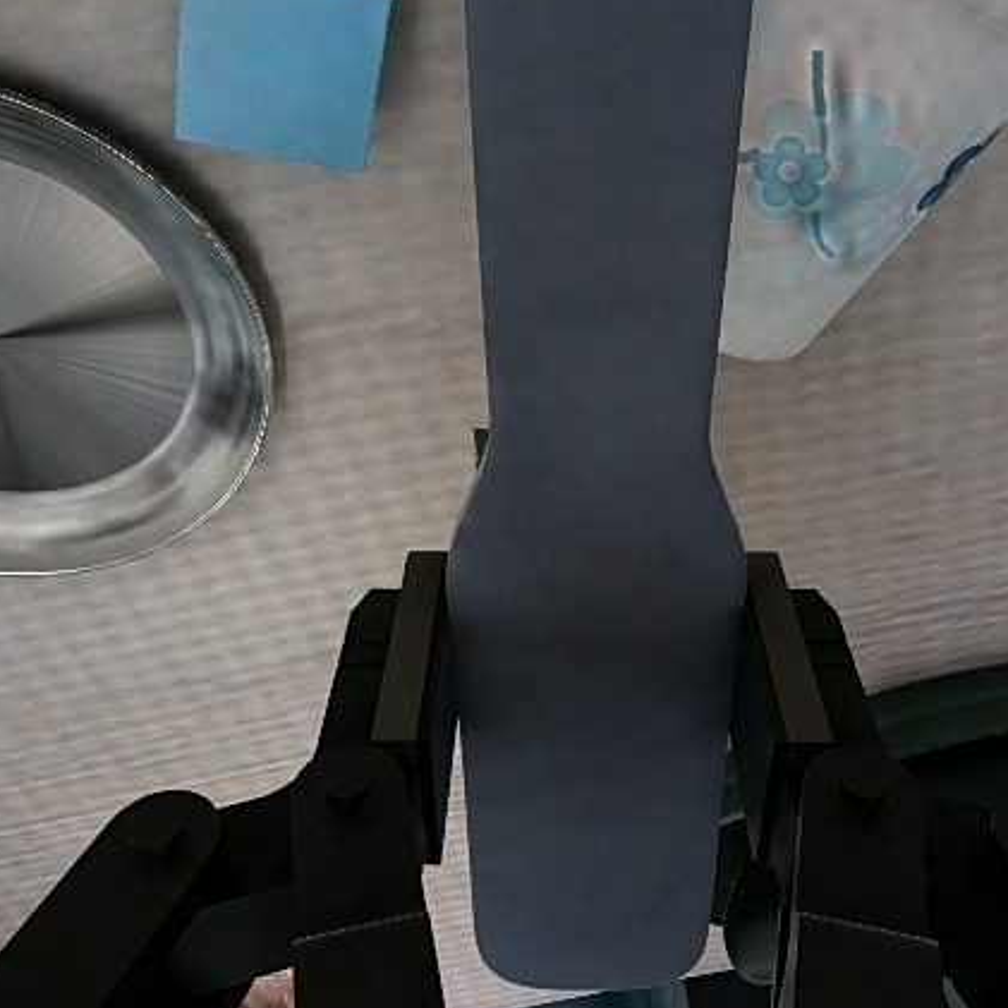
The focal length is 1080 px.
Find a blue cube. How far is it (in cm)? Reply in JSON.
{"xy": [278, 22], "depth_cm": 19.0}
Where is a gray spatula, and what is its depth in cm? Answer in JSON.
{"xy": [604, 173], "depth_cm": 10.0}
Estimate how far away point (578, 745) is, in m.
0.15
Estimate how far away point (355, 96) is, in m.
0.20
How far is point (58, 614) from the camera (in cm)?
32.1
